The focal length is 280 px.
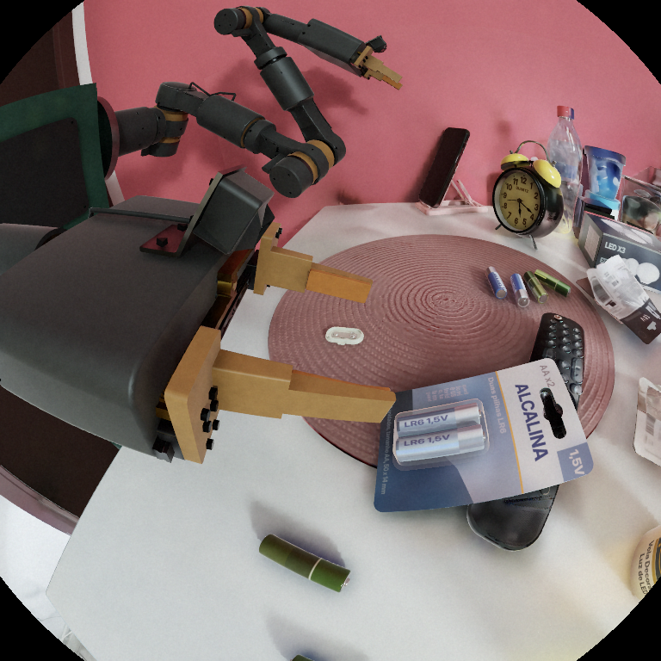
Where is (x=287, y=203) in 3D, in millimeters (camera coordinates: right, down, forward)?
(-112, -326, 675)

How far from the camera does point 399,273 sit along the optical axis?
1.077ft

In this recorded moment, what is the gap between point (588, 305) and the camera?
0.745ft

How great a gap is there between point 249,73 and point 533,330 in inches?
29.73

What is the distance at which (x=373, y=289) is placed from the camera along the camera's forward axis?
12.14 inches

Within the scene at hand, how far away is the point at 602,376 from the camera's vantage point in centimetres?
15.9

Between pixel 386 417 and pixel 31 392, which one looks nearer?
pixel 31 392

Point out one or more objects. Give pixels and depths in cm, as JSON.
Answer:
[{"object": "green battery", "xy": [278, 548], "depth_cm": 11.5}, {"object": "blue white battery packet", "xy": [514, 460], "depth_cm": 11.6}, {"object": "blue tumbler", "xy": [609, 177], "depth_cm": 30.8}, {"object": "yellow black alarm clock", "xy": [516, 189], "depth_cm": 32.2}, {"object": "black white battery packet", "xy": [612, 282], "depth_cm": 21.3}, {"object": "black phone", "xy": [435, 178], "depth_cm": 48.5}]

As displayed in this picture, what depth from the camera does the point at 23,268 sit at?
62mm

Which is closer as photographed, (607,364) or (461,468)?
(461,468)

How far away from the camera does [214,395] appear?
0.08 metres

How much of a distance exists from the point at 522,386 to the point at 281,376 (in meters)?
0.15

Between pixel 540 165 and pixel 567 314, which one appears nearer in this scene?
pixel 567 314

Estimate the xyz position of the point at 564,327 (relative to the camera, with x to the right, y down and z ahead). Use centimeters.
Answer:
(18.8, -0.2, 17.4)

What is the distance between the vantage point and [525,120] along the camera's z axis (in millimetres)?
377

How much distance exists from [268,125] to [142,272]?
44.7 cm

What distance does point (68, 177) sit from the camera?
0.23 m

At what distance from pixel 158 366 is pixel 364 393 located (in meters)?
0.06
